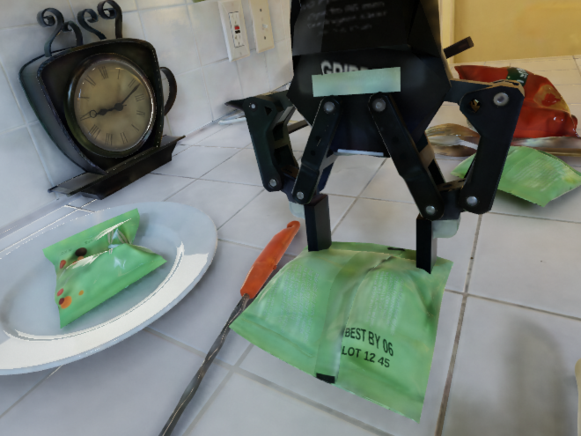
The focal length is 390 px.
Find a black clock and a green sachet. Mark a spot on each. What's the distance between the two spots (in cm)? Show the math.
Black clock: pixel (126, 141), depth ≈ 52.9 cm
Green sachet: pixel (364, 326), depth ≈ 17.1 cm
Difference across the image ≈ 25.3 cm
Depth difference = 52.9 - 17.1 = 35.8 cm
Total distance = √(difference across the image² + depth difference²) = √(25.3² + 35.8²) = 43.8 cm
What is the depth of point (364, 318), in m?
0.175
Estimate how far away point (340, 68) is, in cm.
19.3
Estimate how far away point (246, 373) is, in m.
0.229
